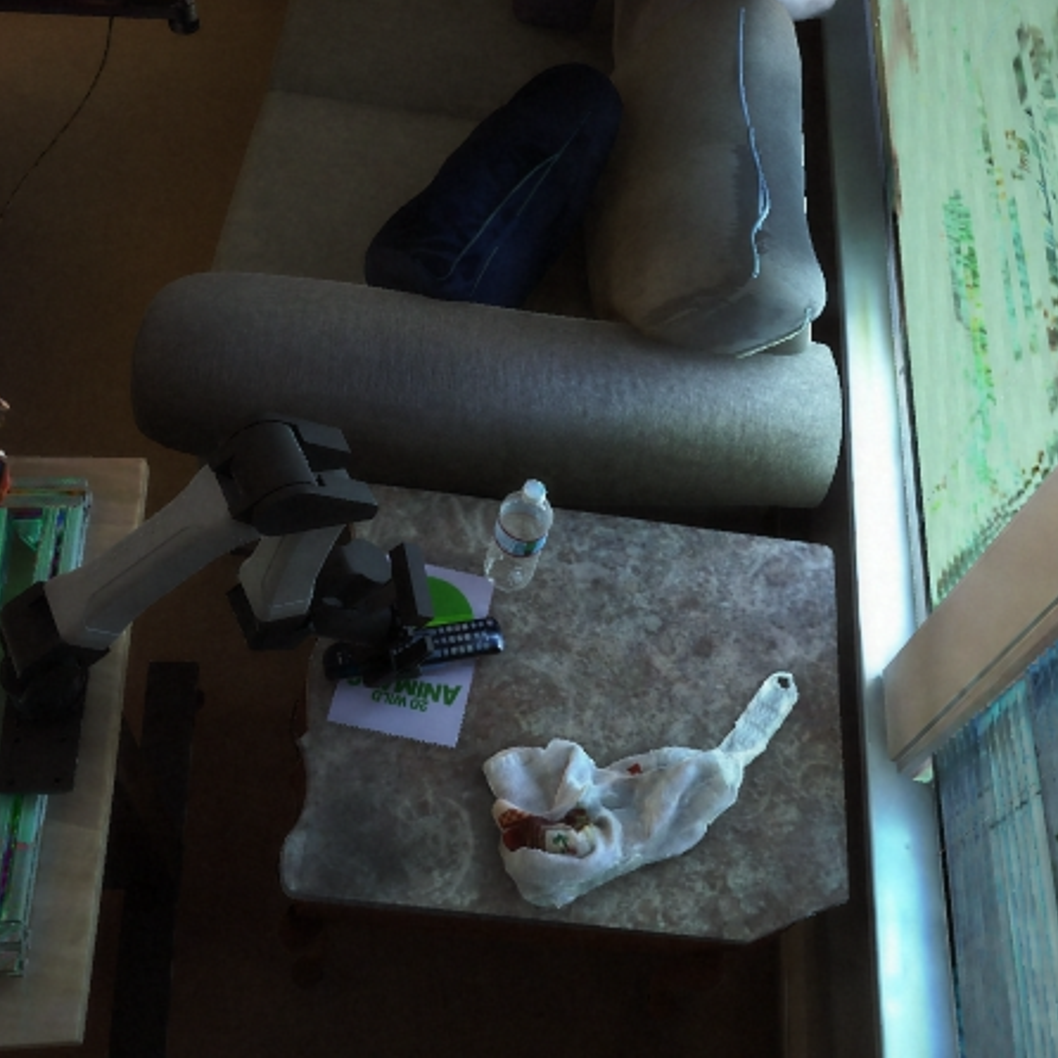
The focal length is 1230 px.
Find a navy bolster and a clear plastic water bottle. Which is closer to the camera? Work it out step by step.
Navy bolster: pixel (496, 250), depth ≈ 168.1 cm
Clear plastic water bottle: pixel (504, 572), depth ≈ 151.9 cm
Depths: 151.9 < 168.1
Closer to the camera: clear plastic water bottle
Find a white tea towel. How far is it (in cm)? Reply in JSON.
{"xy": [556, 859], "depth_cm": 131.9}
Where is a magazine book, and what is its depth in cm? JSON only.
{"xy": [397, 710], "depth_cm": 145.7}
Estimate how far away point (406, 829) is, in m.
1.39
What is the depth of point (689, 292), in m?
1.55
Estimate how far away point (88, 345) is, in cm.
233.0
